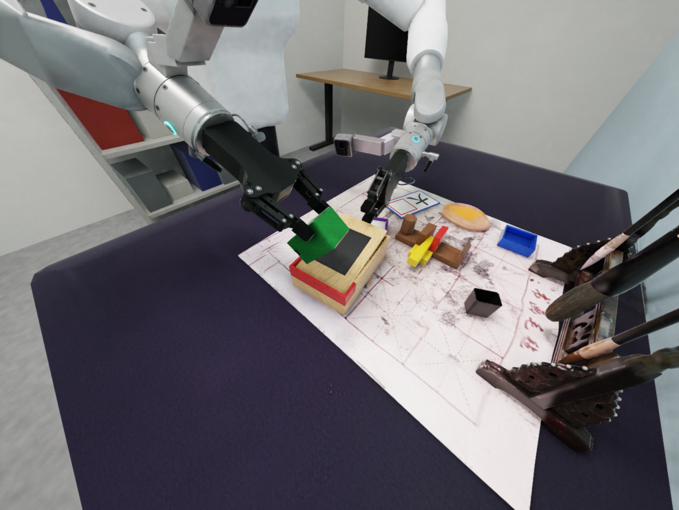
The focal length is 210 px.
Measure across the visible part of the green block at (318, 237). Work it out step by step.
Real size ≈ 7.0 cm
Edges: (299, 253), (341, 219)
Size in pixels = √((341 - 299)² + (253 - 219)²) = 54 px
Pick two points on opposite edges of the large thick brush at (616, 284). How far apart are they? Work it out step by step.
Real size ≈ 2.6 cm
Edges: (609, 269), (621, 293)
Size in pixels = √((621 - 609)² + (293 - 269)²) = 27 px
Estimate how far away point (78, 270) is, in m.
0.385
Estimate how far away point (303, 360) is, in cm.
29.1
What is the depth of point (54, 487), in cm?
69.7
